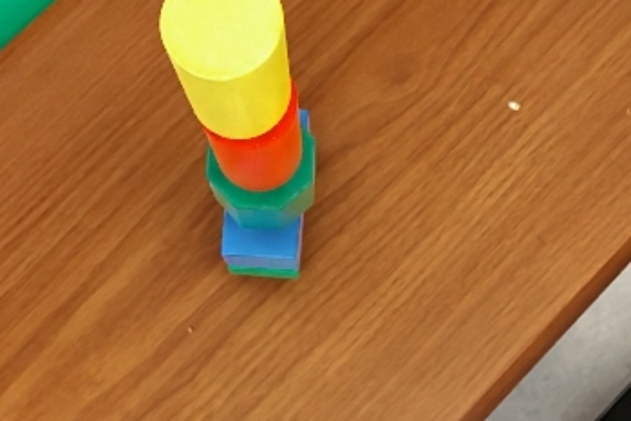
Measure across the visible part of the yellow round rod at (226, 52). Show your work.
True size ~ 3.0 cm
Edges: (177, 75), (283, 27)
Size in the image = sqrt((283 - 177)**2 + (75 - 27)**2) = 116 px
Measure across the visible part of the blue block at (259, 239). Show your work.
True size ~ 3.0 cm
Edges: (222, 237), (301, 242)
Size in the image = sqrt((301 - 222)**2 + (242 - 237)**2) = 79 px
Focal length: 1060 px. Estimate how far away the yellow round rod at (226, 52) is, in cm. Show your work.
Distance from the camera = focal length * true size / size in the image = 1060 * 3.0 / 116 = 27.4 cm
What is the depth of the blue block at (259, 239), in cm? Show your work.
Distance from the camera = focal length * true size / size in the image = 1060 * 3.0 / 79 = 40.3 cm
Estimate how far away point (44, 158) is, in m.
0.464
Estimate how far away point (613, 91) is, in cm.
45.8
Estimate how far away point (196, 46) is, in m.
0.255
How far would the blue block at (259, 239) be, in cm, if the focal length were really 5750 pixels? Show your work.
Distance from the camera = focal length * true size / size in the image = 5750 * 3.0 / 79 = 218.4 cm
